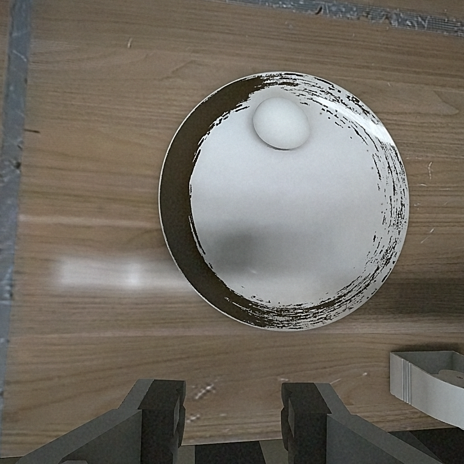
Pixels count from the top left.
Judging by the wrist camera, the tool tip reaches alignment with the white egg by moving up.
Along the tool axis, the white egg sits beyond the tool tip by 142 millimeters.
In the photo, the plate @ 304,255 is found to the right of the gripper.
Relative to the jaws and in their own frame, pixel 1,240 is 214 millimeters to the left, 51 millimeters up and 153 millimeters forward.
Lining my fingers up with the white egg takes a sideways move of 37 millimeters to the right.
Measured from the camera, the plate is 274 millimeters away.
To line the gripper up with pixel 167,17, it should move 66 millimeters to the left and 279 millimeters up.
